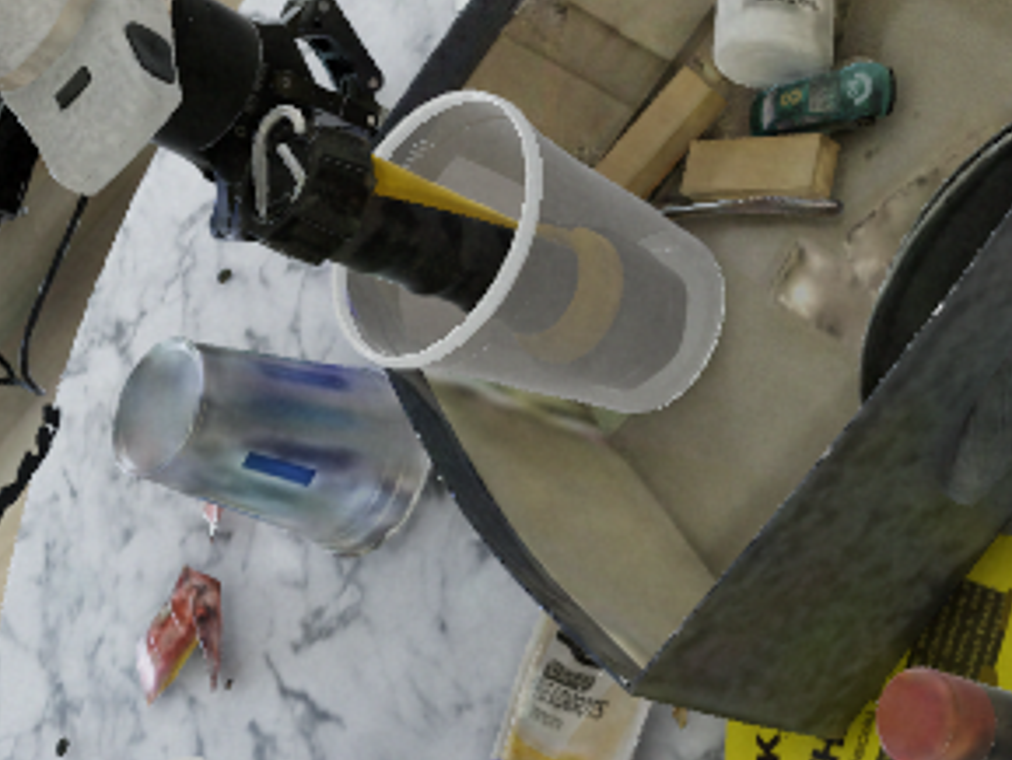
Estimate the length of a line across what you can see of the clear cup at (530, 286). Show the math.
True size ≈ 9.5 cm
Opposite edges: (495, 381), (578, 161)
Apparent size = √((578 - 495)² + (381 - 161)²) = 235 px
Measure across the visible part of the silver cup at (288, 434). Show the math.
True size ≈ 14.8 cm
Opposite edges: (129, 373), (423, 487)
Apparent size = √((423 - 129)² + (487 - 373)²) = 315 px
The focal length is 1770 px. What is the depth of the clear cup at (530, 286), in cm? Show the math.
Depth = focal length · true size / apparent size = 1770 · 9.5 / 235 = 71.6 cm
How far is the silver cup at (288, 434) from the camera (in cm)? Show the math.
Depth = focal length · true size / apparent size = 1770 · 14.8 / 315 = 83.2 cm
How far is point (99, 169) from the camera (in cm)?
75.5
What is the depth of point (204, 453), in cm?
79.9
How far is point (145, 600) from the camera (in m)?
0.976
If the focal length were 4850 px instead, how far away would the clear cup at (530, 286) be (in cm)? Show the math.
Depth = focal length · true size / apparent size = 4850 · 9.5 / 235 = 196.1 cm
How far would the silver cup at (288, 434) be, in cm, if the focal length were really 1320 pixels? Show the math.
Depth = focal length · true size / apparent size = 1320 · 14.8 / 315 = 62.0 cm
